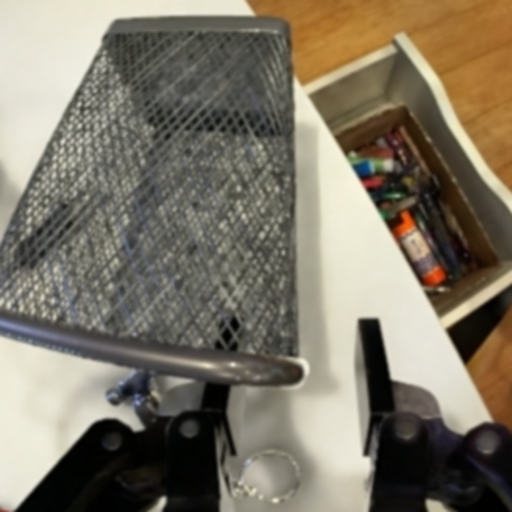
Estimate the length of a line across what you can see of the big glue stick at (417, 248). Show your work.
Actual size ≈ 8.2 cm
Opposite edges: (402, 224), (437, 282)
Size in the image = √((437 - 402)² + (282 - 224)²) = 68 px
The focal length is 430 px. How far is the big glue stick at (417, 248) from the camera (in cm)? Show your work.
Distance = focal length · actual size / size in the image = 430 · 8.2 / 68 = 51.9 cm
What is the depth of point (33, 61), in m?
0.199
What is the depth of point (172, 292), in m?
0.177
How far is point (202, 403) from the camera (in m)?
0.098
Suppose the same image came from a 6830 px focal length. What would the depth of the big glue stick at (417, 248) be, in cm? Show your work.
Distance = focal length · actual size / size in the image = 6830 · 8.2 / 68 = 823.6 cm
